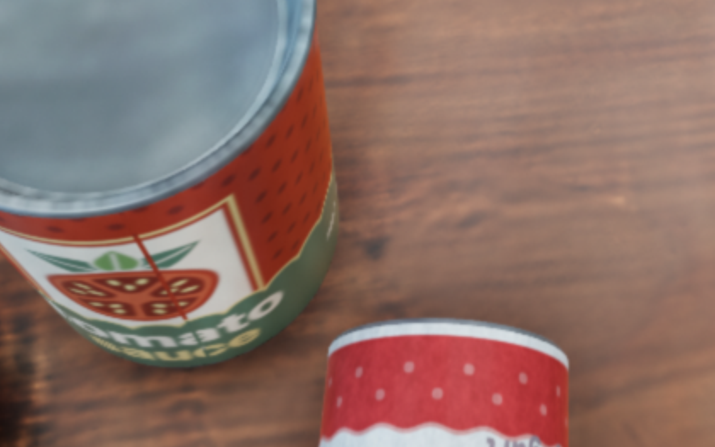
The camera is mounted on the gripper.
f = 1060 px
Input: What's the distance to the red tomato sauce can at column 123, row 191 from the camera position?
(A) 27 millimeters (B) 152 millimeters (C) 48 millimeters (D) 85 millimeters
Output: B
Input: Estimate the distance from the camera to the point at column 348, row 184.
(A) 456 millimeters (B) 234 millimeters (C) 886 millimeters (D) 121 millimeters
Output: B
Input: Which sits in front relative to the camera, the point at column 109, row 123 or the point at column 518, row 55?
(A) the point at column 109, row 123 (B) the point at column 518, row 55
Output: A
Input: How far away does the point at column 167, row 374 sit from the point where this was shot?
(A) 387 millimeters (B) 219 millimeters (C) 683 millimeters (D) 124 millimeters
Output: B
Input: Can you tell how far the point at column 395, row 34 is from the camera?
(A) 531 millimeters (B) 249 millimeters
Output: B
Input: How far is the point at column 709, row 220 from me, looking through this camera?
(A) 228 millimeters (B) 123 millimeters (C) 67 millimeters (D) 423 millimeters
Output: A
